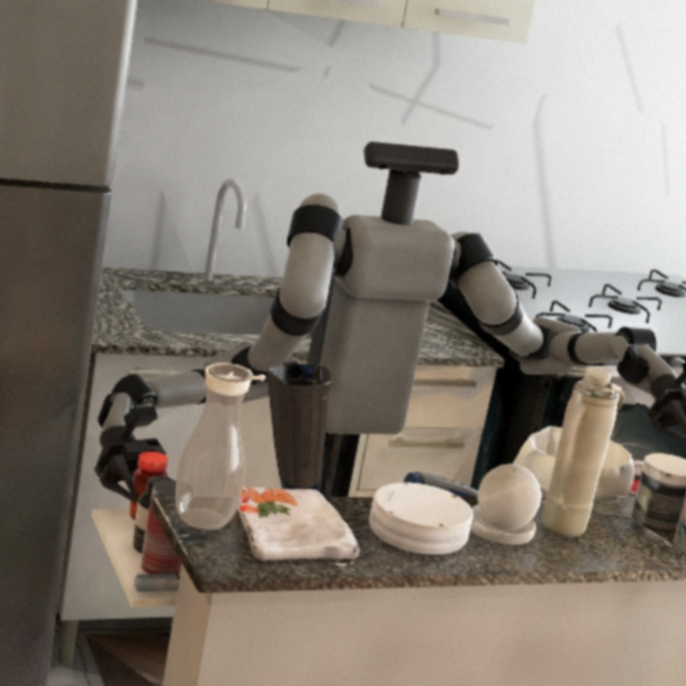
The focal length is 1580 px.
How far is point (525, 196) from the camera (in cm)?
420.1
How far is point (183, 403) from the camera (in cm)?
284.1
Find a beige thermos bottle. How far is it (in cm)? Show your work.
Location: (563, 489)
Opposite edges: (556, 454), (602, 465)
Apparent size = √((602 − 556)² + (465 − 454)²) = 47 px
Real size ≈ 7.5 cm
Depth = focal length × real size ÷ apparent size = 1580 × 7.5 ÷ 47 = 252.1 cm
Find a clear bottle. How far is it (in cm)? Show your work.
Location: (213, 473)
Opposite edges: (200, 528), (227, 396)
Apparent size = √((227 − 200)² + (528 − 396)²) = 135 px
Real size ≈ 20.7 cm
Depth = focal length × real size ÷ apparent size = 1580 × 20.7 ÷ 135 = 242.3 cm
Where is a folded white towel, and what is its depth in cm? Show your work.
Location: (285, 515)
Opposite edges: (243, 523), (345, 523)
Apparent size = 345 − 243 = 102 px
Real size ≈ 15.6 cm
Depth = focal length × real size ÷ apparent size = 1580 × 15.6 ÷ 102 = 241.6 cm
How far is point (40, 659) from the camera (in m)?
3.342
